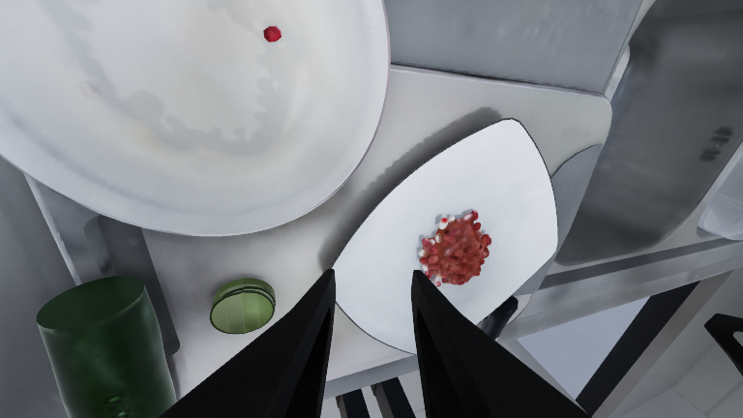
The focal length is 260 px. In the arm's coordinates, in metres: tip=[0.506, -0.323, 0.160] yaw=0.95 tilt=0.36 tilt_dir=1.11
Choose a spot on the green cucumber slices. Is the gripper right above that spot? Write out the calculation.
Green cucumber slices: pixel (249, 306)
Going straight down, the gripper lands at: (335, 208)
Gap right in the image ≈ -0.060 m
Gap up in the image ≈ -0.050 m
Image right, in the arm's axes = (cos(yaw), sin(yaw)) = (cos(0.95), sin(0.95)) = (0.582, 0.813)
Image up, in the arm's axes = (-sin(yaw), cos(yaw)) = (-0.813, 0.582)
Move = gap right × image right + gap up × image up = -0.060 × (0.582, 0.813) + (-0.050) × (-0.813, 0.582) = (0.006, -0.078) m
Goal = tip + move = (0.506, -0.323) + (0.006, -0.078) = (0.512, -0.401) m
Distance to move = √(0.006² + (-0.078)²) = 0.078 m
Lined up (within 0.02 m)? 0.078 ≥ 0.02, so no
